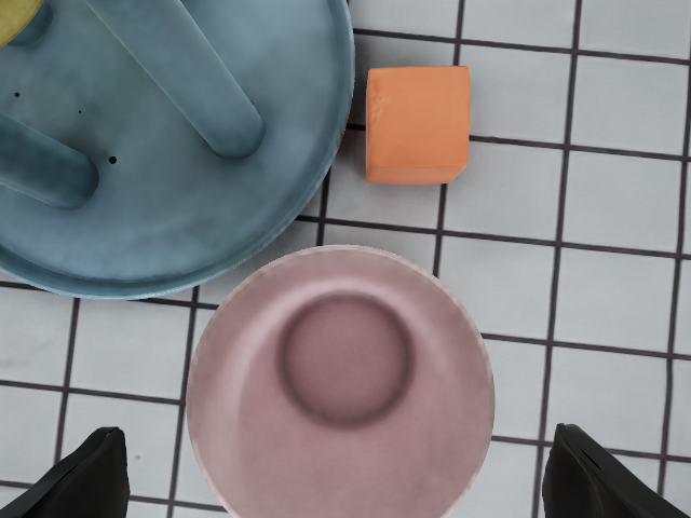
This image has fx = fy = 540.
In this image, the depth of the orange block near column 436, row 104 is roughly 7.2 in.
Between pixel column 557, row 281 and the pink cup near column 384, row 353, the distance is 2.9 in.
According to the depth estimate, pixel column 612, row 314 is 8.4 in from the camera.
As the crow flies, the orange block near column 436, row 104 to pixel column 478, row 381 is 3.8 in.
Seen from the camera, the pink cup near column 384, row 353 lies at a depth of 8.3 in.
